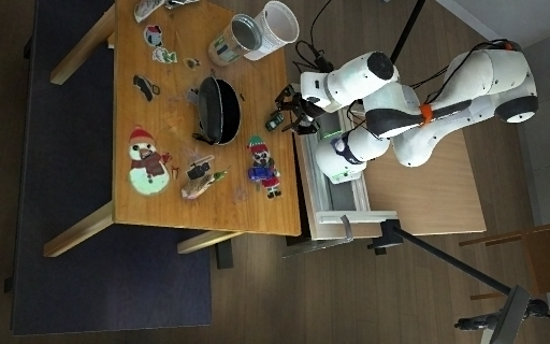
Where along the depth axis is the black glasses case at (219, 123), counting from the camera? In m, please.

1.19

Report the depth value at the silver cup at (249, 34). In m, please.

1.30

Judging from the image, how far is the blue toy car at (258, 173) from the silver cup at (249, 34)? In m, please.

0.35

